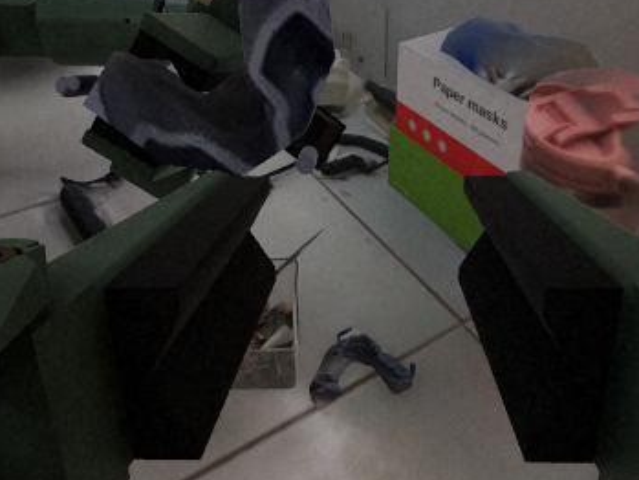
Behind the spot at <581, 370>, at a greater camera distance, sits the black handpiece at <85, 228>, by 51.2 cm.
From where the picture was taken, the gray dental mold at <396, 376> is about 42.1 cm away.
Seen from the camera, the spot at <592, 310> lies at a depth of 5.0 cm.
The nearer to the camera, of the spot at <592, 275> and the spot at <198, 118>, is the spot at <592, 275>.
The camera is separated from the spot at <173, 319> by 5.5 cm.
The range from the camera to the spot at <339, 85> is 74.8 cm.
